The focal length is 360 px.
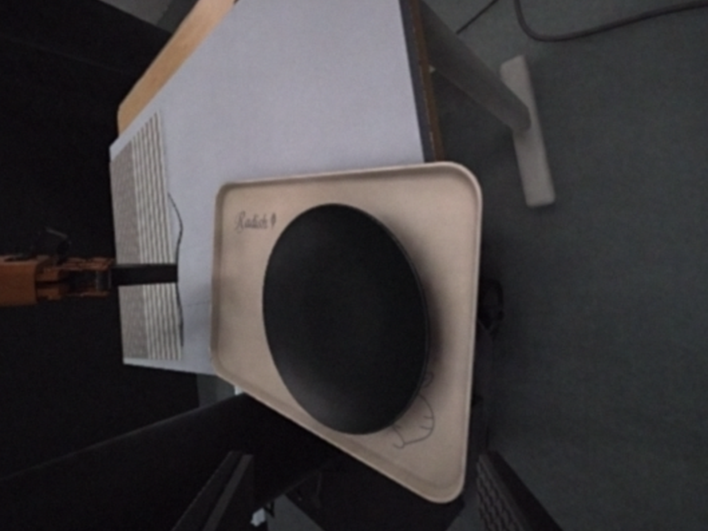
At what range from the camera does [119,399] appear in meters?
1.411

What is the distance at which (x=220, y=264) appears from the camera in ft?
1.639

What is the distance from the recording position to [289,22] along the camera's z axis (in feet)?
1.285

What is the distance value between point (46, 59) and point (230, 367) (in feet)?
5.328

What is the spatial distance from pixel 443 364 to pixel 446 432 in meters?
0.053

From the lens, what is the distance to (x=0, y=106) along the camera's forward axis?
1.242m

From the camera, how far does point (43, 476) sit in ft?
1.188

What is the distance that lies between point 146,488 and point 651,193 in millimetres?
903

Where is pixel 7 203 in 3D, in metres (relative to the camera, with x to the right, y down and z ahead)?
(-1.170, -0.213, 1.207)

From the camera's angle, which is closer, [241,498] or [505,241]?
[241,498]

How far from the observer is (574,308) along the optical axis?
75.6cm

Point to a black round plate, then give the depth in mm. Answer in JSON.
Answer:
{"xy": [324, 339], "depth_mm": 359}

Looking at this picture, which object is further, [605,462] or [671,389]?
[605,462]

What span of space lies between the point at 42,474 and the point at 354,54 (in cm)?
51.2

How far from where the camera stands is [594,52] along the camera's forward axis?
700mm

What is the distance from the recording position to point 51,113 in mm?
1354

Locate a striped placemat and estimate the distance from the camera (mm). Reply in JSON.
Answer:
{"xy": [134, 225], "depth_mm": 729}

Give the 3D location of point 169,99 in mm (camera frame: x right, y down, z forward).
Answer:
(-320, -291, 607)

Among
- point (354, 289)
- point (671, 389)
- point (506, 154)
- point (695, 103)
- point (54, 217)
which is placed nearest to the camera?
point (354, 289)
